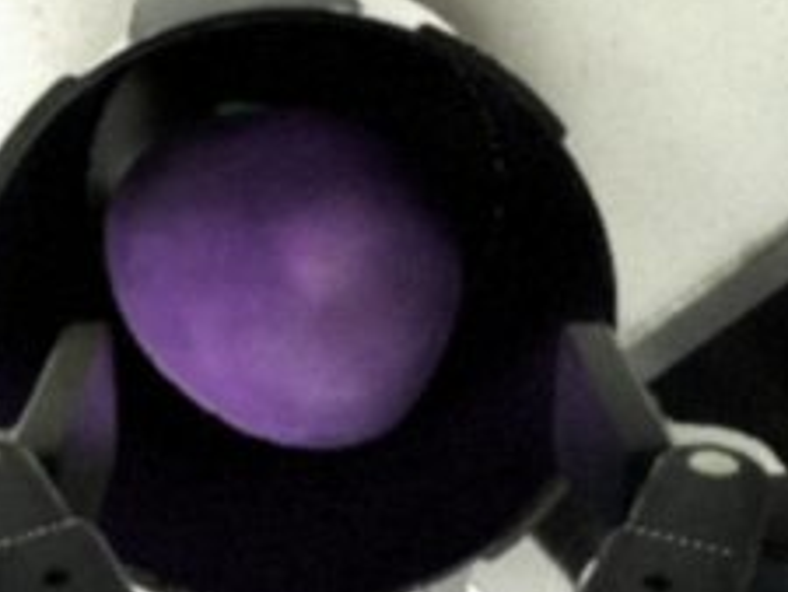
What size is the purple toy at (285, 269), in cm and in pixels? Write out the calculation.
Real size: about 7.5 cm
Opposite edges: (118, 186), (444, 349)
Size in the image = sqrt((444 - 118)^2 + (349 - 186)^2) = 364 px
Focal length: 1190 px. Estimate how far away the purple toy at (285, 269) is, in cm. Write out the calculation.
Depth = focal length * real size / size in the image = 1190 * 7.5 / 364 = 24.5 cm
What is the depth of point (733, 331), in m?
0.289
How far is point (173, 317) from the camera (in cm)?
22.8
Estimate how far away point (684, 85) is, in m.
0.277
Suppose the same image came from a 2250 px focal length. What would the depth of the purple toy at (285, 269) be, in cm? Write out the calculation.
Depth = focal length * real size / size in the image = 2250 * 7.5 / 364 = 46.4 cm
